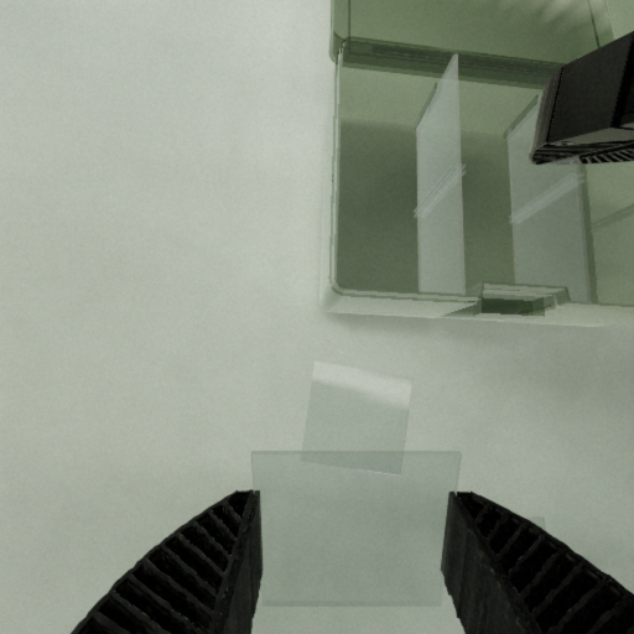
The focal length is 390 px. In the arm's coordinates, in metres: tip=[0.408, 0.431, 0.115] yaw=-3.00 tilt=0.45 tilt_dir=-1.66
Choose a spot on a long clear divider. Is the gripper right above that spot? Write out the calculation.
Long clear divider: pixel (443, 245)
Spot straight below the gripper: (317, 463)
Gap right in the picture ≈ 0.052 m
Gap up in the picture ≈ 0.099 m
Picture right, in the arm's axes = (cos(yaw), sin(yaw)) = (cos(-3.00), sin(-3.00)) = (-0.990, -0.141)
Picture up, in the arm's axes = (-sin(yaw), cos(yaw)) = (0.141, -0.990)
Move = gap right × picture right + gap up × picture up = 0.052 × (-0.990, -0.141) + 0.099 × (0.141, -0.990) = (-0.038, -0.105) m
New position = tip + move = (0.408, 0.431) + (-0.038, -0.105) = (0.370, 0.326) m
Length of the move = √((-0.038)² + (-0.105)²) = 0.112 m
Lined up (within 0.02 m)? 0.112 ≥ 0.02, so no
